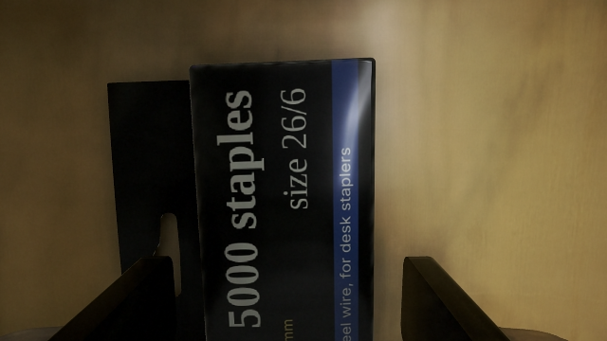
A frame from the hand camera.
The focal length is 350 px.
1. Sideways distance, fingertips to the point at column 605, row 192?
Right: 0.099 meters.
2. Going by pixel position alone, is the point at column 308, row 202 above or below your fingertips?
Above.
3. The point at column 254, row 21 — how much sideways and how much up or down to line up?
Left: 0.010 meters / up: 0.071 meters.
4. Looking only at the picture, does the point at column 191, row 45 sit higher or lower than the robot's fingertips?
Higher.
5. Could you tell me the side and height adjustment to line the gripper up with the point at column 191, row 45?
Left: 0.029 meters / up: 0.064 meters.
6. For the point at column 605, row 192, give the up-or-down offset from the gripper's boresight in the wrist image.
Up: 0.020 meters.
